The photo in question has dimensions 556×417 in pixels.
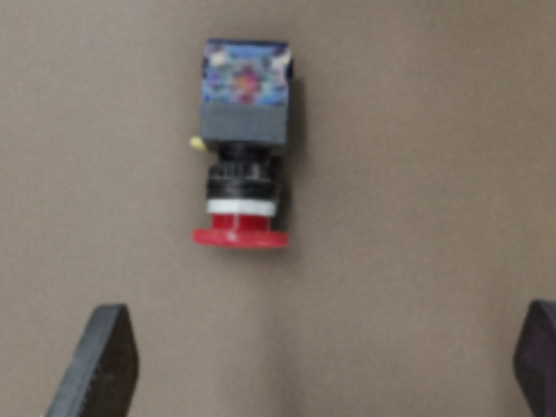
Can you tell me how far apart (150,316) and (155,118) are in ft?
0.277

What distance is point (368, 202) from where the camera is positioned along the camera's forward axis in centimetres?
22.0

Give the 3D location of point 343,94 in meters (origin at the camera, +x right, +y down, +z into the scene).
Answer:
(0.028, -0.050, 0.219)

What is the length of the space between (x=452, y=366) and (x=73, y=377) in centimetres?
17.7

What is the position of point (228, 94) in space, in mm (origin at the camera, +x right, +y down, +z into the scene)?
(-19, -43, 189)

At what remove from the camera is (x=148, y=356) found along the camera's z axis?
0.218m

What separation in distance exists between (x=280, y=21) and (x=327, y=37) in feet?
0.071

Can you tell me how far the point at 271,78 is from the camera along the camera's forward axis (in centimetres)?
18.9

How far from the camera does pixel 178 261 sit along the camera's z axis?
0.218 m

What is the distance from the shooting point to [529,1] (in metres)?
0.221

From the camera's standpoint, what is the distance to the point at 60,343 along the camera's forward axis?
0.712 ft

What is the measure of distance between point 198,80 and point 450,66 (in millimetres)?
109

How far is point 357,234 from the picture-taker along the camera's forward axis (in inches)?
8.65

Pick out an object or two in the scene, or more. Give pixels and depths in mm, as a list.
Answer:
- red button [250, 125]: 187 mm

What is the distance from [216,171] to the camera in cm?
19.2
